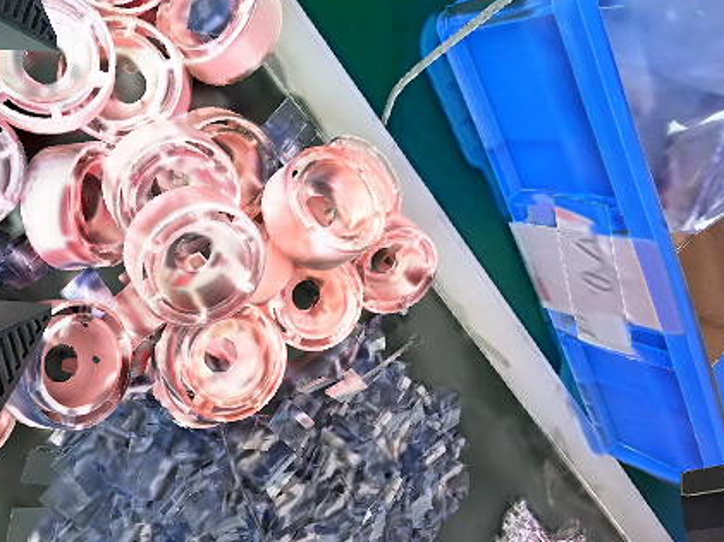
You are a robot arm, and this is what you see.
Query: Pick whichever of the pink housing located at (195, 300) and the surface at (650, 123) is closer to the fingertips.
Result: The pink housing located at (195, 300) — that one's closer.
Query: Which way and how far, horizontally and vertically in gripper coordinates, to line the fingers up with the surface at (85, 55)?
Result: In the gripper's frame, pointing the fingers straight at the surface at (85, 55) calls for a shift of 0.8 centimetres left and 5.2 centimetres up.
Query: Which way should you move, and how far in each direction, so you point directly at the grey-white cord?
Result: Shift 16.2 centimetres right and 7.1 centimetres up.
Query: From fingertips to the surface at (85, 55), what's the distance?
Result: It's 9.5 centimetres.
